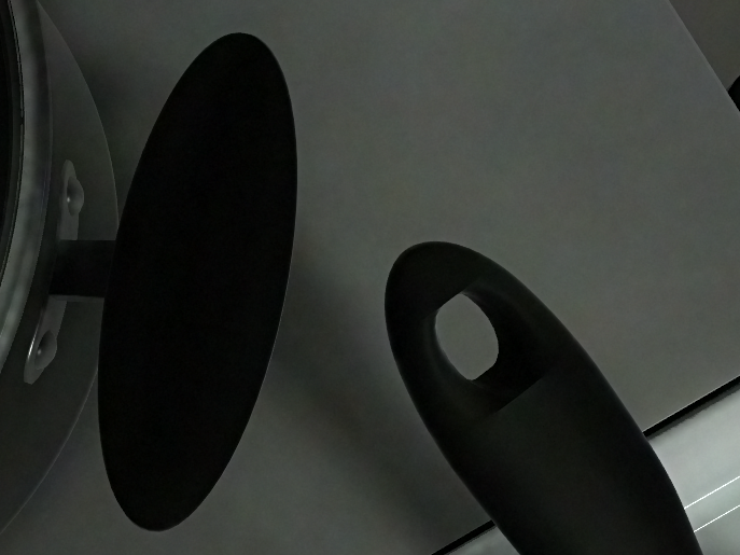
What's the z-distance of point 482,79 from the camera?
0.327 m
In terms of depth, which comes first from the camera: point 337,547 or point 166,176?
point 166,176
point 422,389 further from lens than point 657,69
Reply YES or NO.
NO
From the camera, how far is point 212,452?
0.201 m
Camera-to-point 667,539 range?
0.206 m
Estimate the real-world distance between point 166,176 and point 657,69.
0.175 m
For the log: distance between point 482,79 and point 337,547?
0.141 m
